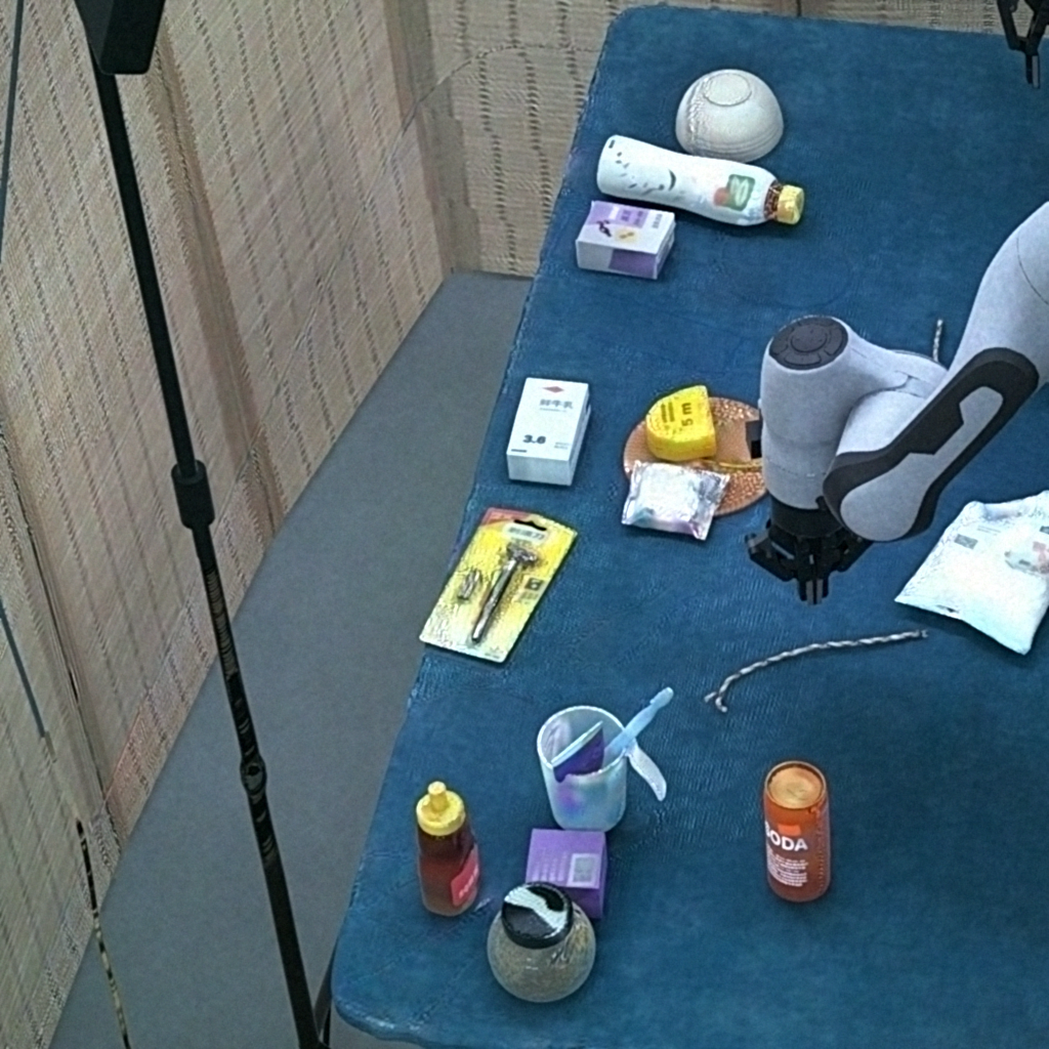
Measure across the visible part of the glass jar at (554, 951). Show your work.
Physical span ≈ 9.6 cm
Opposite edges: (488, 960), (595, 947)
Apparent span = √((595 - 488)² + (960 - 947)²) = 108 px
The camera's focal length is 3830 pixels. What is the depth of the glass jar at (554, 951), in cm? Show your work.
Distance = focal length × physical span / apparent span = 3830 × 9.6 / 108 = 340.4 cm
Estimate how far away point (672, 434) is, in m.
3.849
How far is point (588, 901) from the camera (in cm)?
348.9
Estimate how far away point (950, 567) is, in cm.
370.5
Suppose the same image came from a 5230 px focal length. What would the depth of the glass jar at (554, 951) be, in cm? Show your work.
Distance = focal length × physical span / apparent span = 5230 × 9.6 / 108 = 464.9 cm
